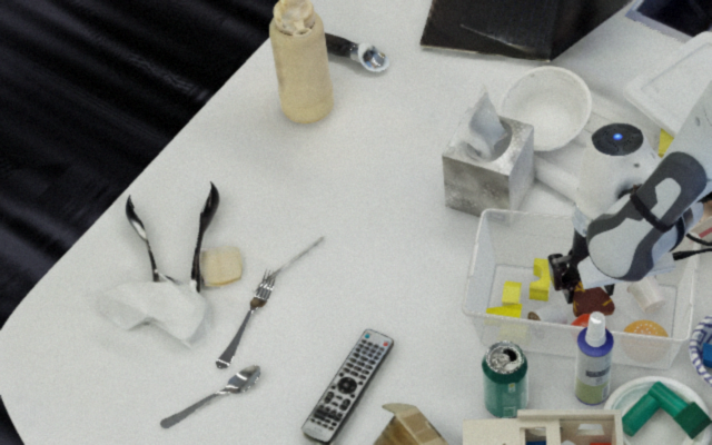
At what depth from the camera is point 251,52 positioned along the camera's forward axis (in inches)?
149.77

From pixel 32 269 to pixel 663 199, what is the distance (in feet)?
6.13

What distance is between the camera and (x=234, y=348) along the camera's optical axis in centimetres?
238.1

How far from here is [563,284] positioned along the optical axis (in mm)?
2318

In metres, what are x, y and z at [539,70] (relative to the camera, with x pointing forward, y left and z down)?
(2.551, -0.299, -0.248)

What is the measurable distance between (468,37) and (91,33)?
1.45 meters

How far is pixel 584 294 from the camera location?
2364mm

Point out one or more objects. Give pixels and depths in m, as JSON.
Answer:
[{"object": "spray bottle", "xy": [591, 388], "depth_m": 2.237}, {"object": "wooden shape sorter box", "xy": [472, 429], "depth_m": 2.115}, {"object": "crumpled tissue", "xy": [168, 303], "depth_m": 2.400}, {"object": "white bowl", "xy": [556, 121], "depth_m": 2.565}, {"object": "beige bottle", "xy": [306, 86], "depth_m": 2.576}, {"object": "green soda can", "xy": [502, 402], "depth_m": 2.228}]

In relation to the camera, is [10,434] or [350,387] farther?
[10,434]

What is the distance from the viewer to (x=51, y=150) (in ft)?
12.02

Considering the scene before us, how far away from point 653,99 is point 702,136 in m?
0.67

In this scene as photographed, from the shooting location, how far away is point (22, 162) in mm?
3646

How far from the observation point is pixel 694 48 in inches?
102.46

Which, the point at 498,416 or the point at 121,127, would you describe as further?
the point at 121,127

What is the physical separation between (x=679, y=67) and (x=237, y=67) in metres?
1.45

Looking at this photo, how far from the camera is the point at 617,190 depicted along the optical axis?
6.948ft

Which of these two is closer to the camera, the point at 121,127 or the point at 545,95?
the point at 545,95

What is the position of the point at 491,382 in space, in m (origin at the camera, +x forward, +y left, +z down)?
(2.200, -0.190, 0.225)
